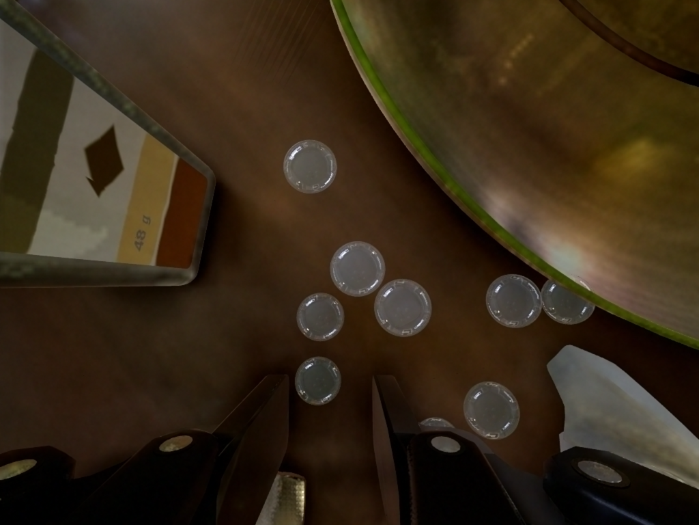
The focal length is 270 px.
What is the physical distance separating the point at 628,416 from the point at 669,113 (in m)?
0.088

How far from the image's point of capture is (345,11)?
7.2 cm

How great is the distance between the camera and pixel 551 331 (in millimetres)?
93

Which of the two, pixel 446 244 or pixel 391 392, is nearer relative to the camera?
pixel 391 392

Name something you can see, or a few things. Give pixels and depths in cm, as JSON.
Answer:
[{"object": "clear round glass", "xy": [321, 381], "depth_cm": 8.4}]

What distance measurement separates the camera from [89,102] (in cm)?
4.8

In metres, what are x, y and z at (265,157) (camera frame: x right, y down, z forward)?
(-0.031, -0.038, 0.098)

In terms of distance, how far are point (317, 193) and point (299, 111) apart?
0.032m

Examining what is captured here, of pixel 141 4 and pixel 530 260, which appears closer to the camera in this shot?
pixel 530 260

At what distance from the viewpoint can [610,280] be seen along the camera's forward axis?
3.64 inches

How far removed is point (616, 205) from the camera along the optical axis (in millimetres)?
92

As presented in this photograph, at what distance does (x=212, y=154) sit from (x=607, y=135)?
0.440 feet

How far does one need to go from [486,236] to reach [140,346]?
12.7cm

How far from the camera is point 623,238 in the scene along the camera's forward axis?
94 millimetres

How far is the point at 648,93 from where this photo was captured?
3.14 inches

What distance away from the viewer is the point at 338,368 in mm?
92

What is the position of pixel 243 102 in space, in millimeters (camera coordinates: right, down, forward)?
(-40, -60, 100)
